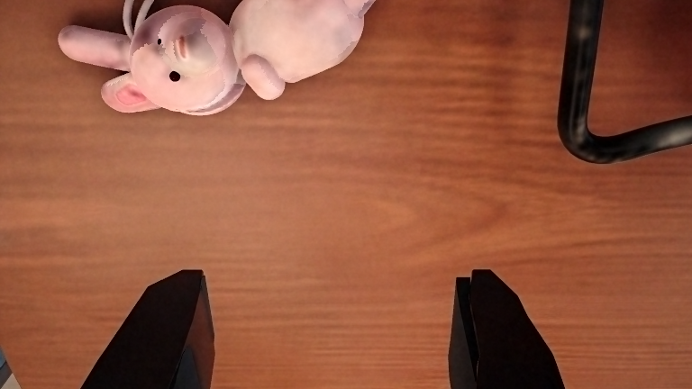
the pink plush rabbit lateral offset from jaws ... Left 1.5 inches
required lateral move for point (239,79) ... Left
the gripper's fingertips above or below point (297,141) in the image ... Below
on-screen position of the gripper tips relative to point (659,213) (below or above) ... Below
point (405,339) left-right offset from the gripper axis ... Right 1.2 inches
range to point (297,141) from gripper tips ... 3.9 inches
